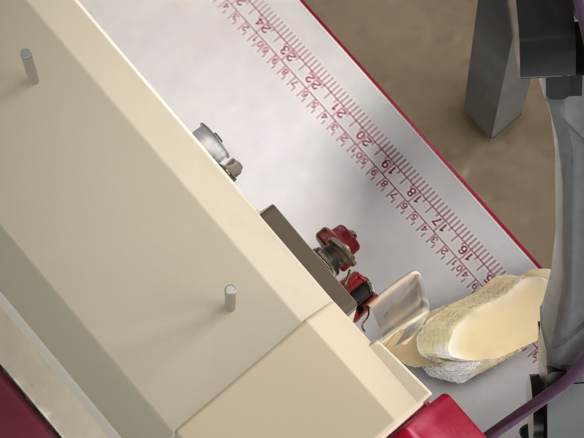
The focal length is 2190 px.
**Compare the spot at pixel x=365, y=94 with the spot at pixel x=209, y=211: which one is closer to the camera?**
the spot at pixel x=209, y=211

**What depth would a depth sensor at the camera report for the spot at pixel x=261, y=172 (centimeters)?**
about 144.6 centimetres

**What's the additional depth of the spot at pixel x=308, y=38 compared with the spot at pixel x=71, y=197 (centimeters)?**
about 45.6 centimetres

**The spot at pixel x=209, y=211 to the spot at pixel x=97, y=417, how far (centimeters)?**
about 12.8 centimetres

